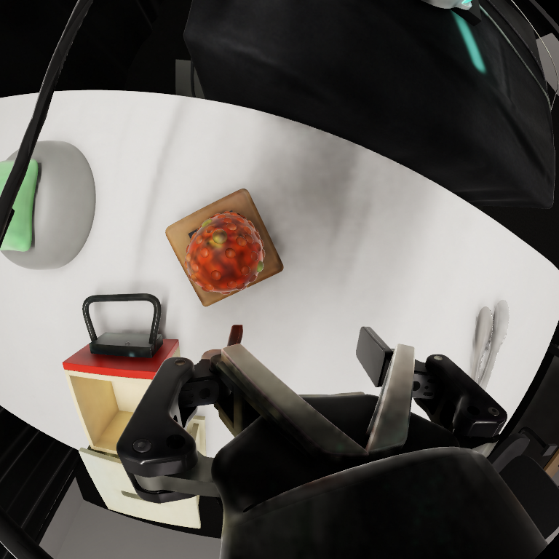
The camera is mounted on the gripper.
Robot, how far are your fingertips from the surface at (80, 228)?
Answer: 26.2 cm
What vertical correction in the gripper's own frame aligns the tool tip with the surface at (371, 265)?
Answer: Up 2.0 cm
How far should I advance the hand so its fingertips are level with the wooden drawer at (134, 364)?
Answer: 5.2 cm
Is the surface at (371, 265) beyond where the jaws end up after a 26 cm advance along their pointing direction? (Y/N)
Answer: N
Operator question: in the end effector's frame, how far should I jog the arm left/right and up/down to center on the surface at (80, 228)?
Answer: Left 23.0 cm / up 7.0 cm
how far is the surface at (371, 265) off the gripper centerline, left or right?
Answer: Right 10.4 cm
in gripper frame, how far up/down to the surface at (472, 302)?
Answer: Down 3.5 cm
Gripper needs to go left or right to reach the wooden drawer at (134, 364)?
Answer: Left
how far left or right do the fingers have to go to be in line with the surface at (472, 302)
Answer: Right 29.2 cm
